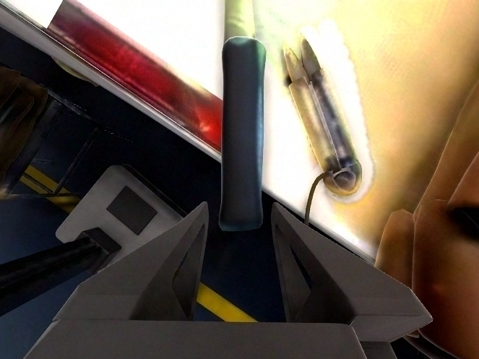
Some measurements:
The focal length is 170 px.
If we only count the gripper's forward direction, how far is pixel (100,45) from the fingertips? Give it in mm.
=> 74
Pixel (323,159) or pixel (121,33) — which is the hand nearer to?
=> pixel (323,159)
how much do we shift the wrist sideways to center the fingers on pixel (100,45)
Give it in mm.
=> 103 to the left
